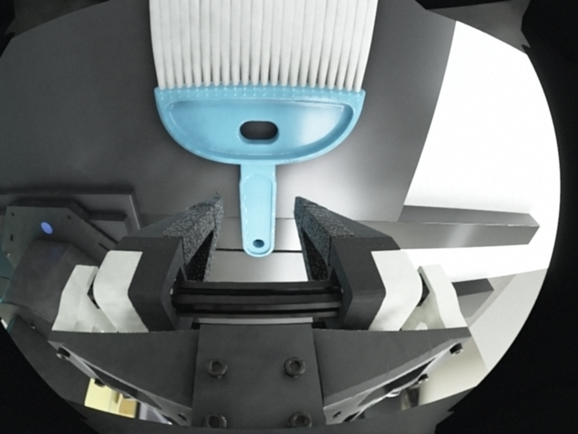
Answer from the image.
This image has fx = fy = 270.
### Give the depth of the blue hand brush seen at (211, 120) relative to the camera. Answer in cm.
About 15.3 centimetres from the camera.

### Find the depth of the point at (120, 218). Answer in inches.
7.3 inches, roughly.

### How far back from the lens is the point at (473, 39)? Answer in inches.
Somewhere near 6.0 inches.

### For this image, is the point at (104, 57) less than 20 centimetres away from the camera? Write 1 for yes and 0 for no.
1

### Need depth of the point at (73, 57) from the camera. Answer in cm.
11.9 centimetres or so.

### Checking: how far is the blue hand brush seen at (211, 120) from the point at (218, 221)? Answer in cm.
Straight line: 6.1 centimetres.

